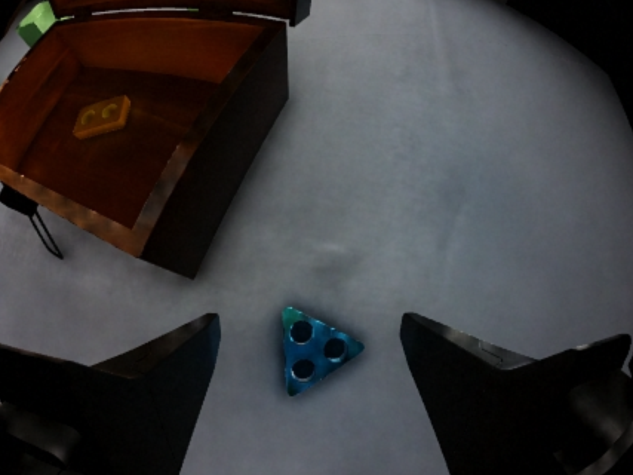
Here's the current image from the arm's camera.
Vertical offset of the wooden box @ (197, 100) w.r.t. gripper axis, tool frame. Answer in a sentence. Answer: In gripper coordinates, the vertical delta from the gripper's pointing axis to the wooden box @ (197, 100) is 109 mm up.
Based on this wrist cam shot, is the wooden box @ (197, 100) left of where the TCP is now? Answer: yes
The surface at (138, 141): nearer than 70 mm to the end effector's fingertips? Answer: no
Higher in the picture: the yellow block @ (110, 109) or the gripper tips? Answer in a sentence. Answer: The yellow block @ (110, 109) is higher in the picture.
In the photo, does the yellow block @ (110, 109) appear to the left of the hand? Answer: yes
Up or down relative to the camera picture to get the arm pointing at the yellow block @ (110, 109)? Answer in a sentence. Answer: In this camera frame, the fingers aim at the yellow block @ (110, 109) once they move up.
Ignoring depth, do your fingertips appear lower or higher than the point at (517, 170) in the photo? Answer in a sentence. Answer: The fingertips are lower in the photo.
